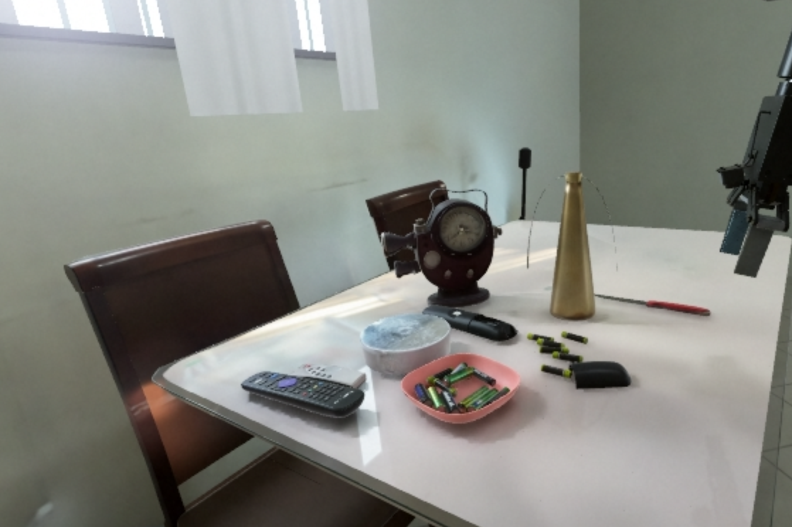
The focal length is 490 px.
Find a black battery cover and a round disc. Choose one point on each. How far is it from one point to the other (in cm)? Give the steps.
Black battery cover: pixel (587, 371), depth ~ 65.1 cm
Round disc: pixel (393, 340), depth ~ 73.6 cm
Difference in the image plane ~ 26.9 cm
Depth difference = 73.6 - 65.1 = 8.5 cm
Distance = sqrt(difference in the image plane**2 + depth difference**2) = sqrt(26.9**2 + 8.5**2) = 28.2 cm
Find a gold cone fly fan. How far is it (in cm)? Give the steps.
Pixel: (574, 291)
Edges: (573, 171), (573, 321)
Span in the image = 321 - 171 = 150 px
Actual span ~ 25.6 cm
Depth = focal length * actual span / span in the image = 490 * 25.6 / 150 = 83.6 cm
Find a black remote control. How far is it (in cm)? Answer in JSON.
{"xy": [482, 325], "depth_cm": 81.7}
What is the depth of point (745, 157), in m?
0.626
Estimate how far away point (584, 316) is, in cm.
85.2
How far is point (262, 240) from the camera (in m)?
1.158
